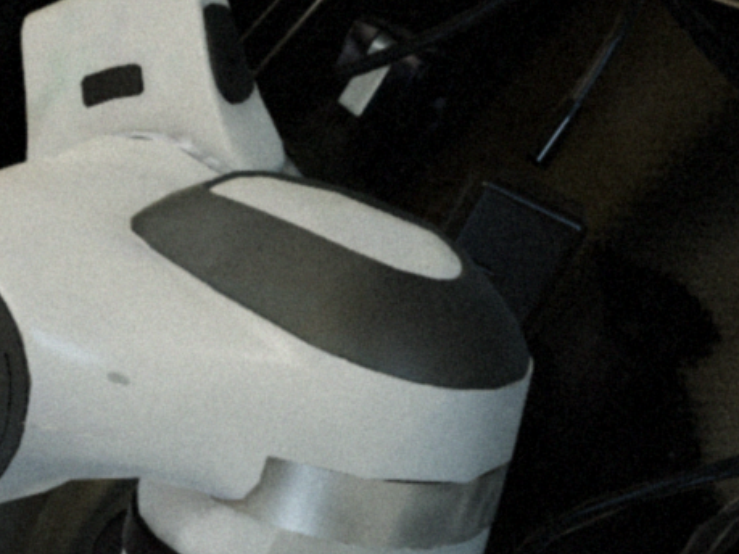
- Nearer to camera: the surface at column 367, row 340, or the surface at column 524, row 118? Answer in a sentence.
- The surface at column 367, row 340 is closer to the camera.
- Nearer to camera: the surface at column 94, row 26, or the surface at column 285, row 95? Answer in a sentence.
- The surface at column 94, row 26 is closer to the camera.
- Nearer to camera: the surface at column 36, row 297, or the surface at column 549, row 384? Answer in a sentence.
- The surface at column 36, row 297 is closer to the camera.
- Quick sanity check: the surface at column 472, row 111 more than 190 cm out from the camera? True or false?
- False
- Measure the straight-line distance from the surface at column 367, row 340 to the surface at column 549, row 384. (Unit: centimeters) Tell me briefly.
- Roughly 42.3 cm in a straight line.
